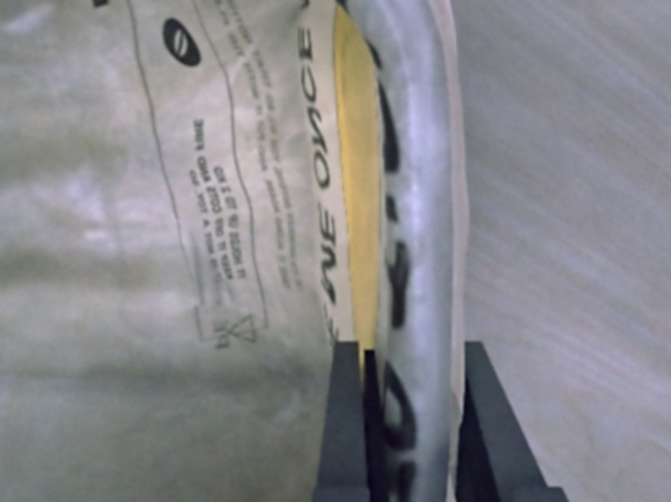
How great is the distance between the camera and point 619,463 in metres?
0.326

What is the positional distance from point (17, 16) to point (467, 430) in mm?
168

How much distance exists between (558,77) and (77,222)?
5.88 inches

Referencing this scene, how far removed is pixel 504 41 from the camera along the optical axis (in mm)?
275

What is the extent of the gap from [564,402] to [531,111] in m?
0.104

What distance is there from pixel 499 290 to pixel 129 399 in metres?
0.124

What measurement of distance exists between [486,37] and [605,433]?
0.476ft

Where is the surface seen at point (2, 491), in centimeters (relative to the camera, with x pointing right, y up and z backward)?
(-8.3, -6.0, -22.9)

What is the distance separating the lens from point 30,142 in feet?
0.841

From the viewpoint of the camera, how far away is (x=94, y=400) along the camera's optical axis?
26.3 centimetres

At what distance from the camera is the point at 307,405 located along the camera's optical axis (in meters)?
0.261

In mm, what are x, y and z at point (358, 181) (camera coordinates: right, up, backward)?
(5, 14, -187)

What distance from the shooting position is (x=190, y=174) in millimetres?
254

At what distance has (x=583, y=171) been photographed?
28.8 cm

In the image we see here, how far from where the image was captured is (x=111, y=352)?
276 millimetres

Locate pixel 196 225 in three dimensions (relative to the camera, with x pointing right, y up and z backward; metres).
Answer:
(-0.040, 0.007, -0.261)

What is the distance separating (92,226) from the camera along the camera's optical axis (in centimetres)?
26.5
